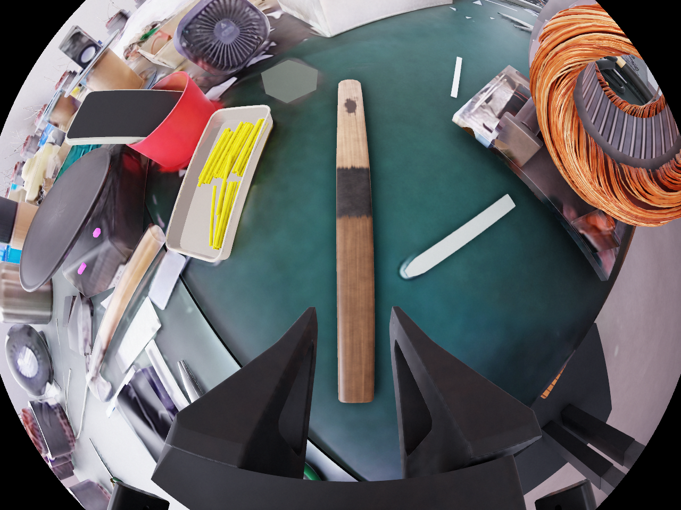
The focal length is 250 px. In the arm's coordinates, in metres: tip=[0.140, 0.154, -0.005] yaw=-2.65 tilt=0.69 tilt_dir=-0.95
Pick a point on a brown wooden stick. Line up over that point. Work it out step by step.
Brown wooden stick: pixel (356, 162)
Going straight down, the gripper lands at: (362, 308)
Error right in the picture ≈ -0.002 m
Error up in the picture ≈ 0.110 m
Picture right, in the arm's axes = (cos(yaw), sin(yaw)) = (cos(-2.65), sin(-2.65)) = (-0.882, -0.472)
Picture up, in the arm's axes = (-sin(yaw), cos(yaw)) = (0.472, -0.882)
Move = error right × picture right + error up × picture up = -0.002 × (-0.882, -0.472) + 0.110 × (0.472, -0.882) = (0.054, -0.096) m
New position = tip + move = (0.140, 0.154) + (0.054, -0.096) = (0.194, 0.058) m
Distance to move = √(0.054² + (-0.096)²) = 0.110 m
Lined up before moving (within 0.02 m)? 0.110 ≥ 0.02, so no
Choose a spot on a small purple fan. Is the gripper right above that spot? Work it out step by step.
Small purple fan: pixel (224, 23)
Going straight down, the gripper lands at: (362, 308)
Error right in the picture ≈ -0.147 m
Error up in the picture ≈ 0.317 m
Picture right, in the arm's axes = (cos(yaw), sin(yaw)) = (cos(-2.65), sin(-2.65)) = (-0.882, -0.472)
Picture up, in the arm's axes = (-sin(yaw), cos(yaw)) = (0.472, -0.882)
Move = error right × picture right + error up × picture up = -0.147 × (-0.882, -0.472) + 0.317 × (0.472, -0.882) = (0.279, -0.210) m
New position = tip + move = (0.140, 0.154) + (0.279, -0.210) = (0.419, -0.056) m
Distance to move = √(0.279² + (-0.210)²) = 0.349 m
Lined up (within 0.02 m)? 0.349 ≥ 0.02, so no
